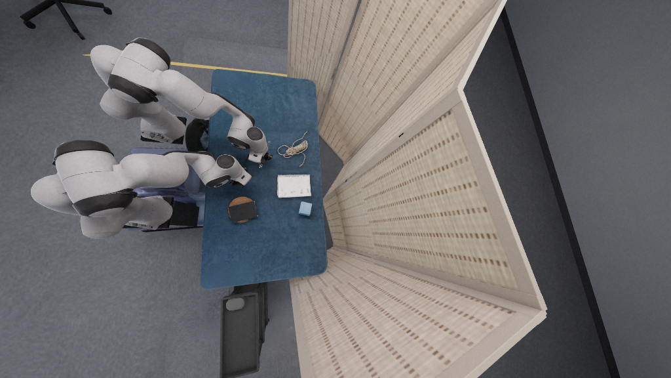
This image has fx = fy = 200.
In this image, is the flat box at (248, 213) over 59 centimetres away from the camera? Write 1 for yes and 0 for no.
1
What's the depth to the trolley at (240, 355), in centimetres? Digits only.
113.1
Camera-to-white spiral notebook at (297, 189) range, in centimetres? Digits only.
130.4
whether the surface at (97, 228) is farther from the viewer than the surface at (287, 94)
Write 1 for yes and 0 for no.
0
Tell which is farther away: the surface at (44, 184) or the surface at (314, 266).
surface at (314, 266)
